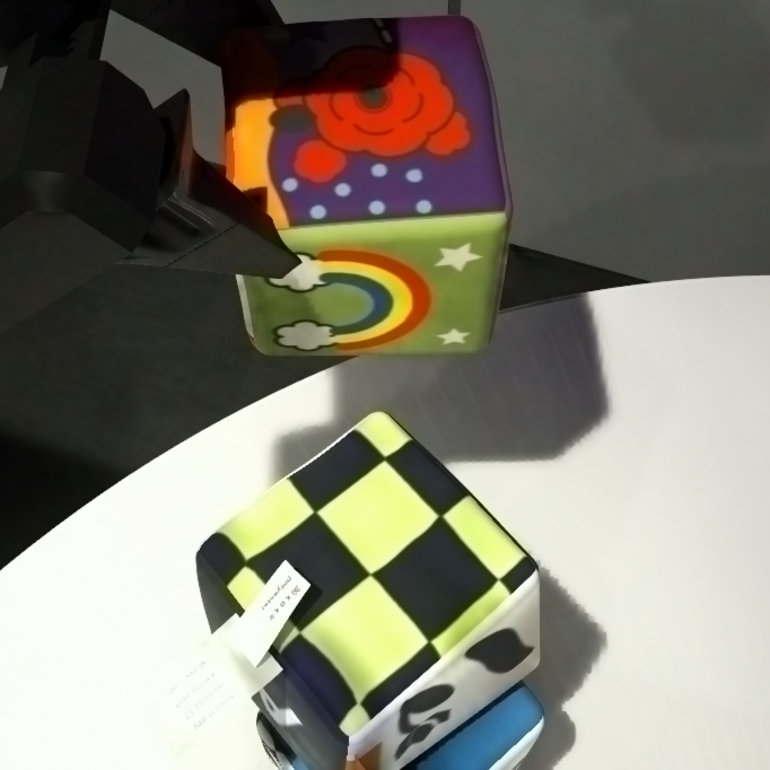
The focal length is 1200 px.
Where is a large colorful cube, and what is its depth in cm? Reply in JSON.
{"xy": [382, 202], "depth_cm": 32.7}
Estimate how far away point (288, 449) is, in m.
0.533
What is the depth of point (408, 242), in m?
0.331
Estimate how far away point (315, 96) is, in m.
0.342
